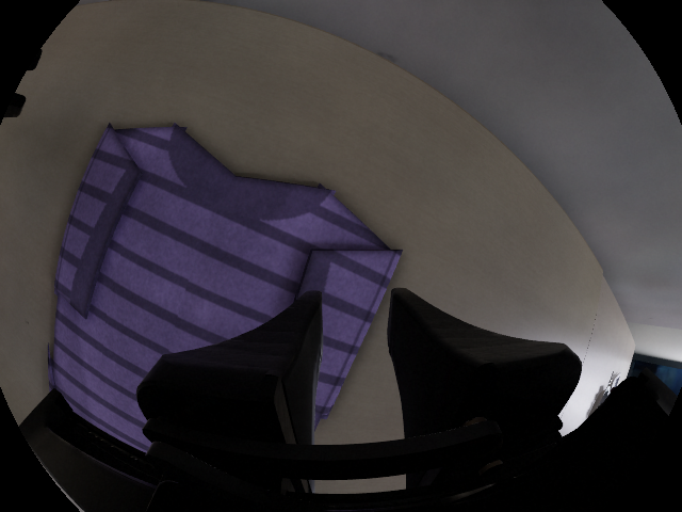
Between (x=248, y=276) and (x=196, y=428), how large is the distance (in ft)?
0.426

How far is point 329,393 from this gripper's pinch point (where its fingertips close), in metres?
0.099

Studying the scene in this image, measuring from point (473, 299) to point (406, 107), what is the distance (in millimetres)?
182

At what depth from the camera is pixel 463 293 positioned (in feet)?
0.662

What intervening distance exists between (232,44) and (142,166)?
0.129 metres

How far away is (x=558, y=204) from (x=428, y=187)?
0.820ft

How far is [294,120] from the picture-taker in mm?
163

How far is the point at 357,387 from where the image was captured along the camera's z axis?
0.574 ft

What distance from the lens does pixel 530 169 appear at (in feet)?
0.781

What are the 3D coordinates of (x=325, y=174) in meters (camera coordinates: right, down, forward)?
(-0.011, -0.057, 0.169)

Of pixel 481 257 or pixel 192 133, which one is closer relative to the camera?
pixel 192 133

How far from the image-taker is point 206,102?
0.144 m

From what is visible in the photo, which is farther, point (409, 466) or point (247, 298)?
point (247, 298)

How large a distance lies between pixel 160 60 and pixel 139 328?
0.218m

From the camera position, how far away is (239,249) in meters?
0.149

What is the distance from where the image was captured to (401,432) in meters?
0.187

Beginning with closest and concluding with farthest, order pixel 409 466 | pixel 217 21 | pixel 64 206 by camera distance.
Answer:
1. pixel 409 466
2. pixel 64 206
3. pixel 217 21

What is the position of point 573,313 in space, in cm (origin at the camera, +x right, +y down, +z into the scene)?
(37.9, 9.3, 27.8)

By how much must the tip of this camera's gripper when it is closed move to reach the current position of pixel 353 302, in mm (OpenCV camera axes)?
(3, 9, 67)

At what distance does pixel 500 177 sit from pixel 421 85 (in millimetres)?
124

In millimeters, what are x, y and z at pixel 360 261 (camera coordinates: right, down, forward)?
(13, 4, 166)

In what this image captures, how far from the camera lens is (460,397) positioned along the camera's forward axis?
30mm

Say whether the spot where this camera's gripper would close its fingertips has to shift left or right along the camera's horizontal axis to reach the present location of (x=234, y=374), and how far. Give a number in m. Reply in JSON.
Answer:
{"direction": "left", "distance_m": 0.019}

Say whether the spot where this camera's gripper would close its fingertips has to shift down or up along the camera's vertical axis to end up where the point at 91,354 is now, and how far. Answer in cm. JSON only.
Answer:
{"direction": "down", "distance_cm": 5.4}

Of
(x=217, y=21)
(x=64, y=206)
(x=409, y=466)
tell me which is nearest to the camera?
(x=409, y=466)

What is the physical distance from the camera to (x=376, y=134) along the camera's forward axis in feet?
0.591

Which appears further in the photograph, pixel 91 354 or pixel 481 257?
pixel 481 257
